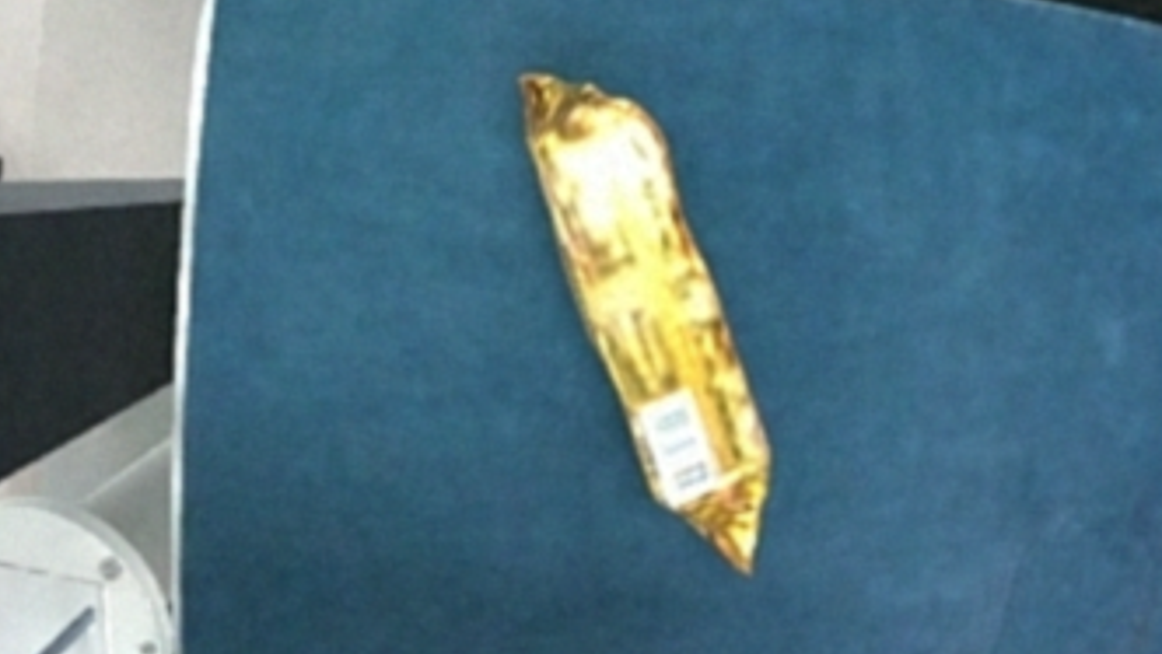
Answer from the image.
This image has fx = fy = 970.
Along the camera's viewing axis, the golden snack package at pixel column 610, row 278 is 0.325 m out.
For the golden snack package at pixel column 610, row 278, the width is 0.045 m.
